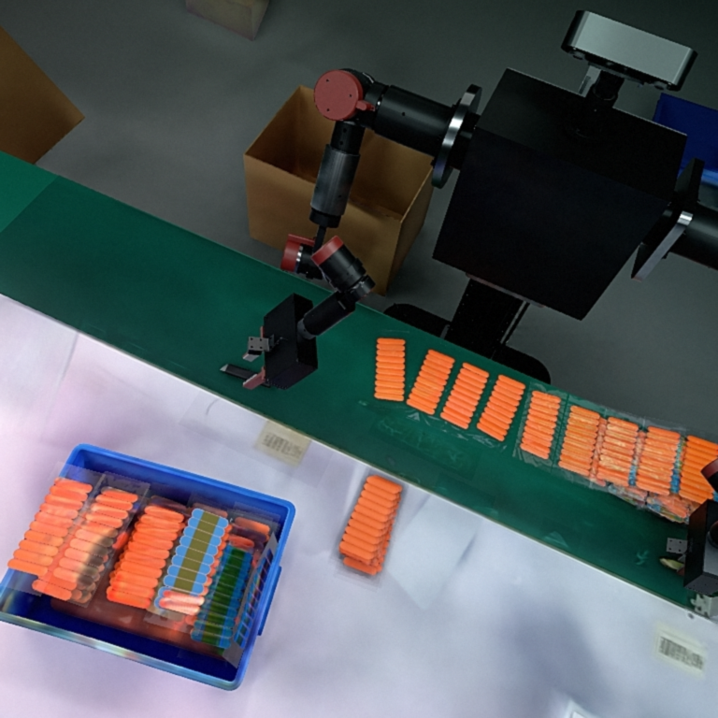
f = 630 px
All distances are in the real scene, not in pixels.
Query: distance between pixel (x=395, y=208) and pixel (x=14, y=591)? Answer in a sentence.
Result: Going straight from pixel (x=395, y=208) to pixel (x=14, y=591) covers 1.98 m.
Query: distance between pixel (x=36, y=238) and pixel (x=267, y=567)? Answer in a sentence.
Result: Going straight from pixel (x=36, y=238) to pixel (x=267, y=567) covers 0.94 m.
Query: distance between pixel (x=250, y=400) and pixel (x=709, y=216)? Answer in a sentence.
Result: Going straight from pixel (x=250, y=400) to pixel (x=709, y=216) covers 0.88 m.
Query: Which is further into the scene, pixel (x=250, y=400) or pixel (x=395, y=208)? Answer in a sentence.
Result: Between pixel (x=250, y=400) and pixel (x=395, y=208), the greater distance from the camera belongs to pixel (x=395, y=208).
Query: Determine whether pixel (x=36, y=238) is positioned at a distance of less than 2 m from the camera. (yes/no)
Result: Yes
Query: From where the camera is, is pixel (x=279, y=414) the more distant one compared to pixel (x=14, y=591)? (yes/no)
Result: Yes
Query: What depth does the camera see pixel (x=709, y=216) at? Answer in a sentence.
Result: Pixel (x=709, y=216) is at a depth of 0.95 m.
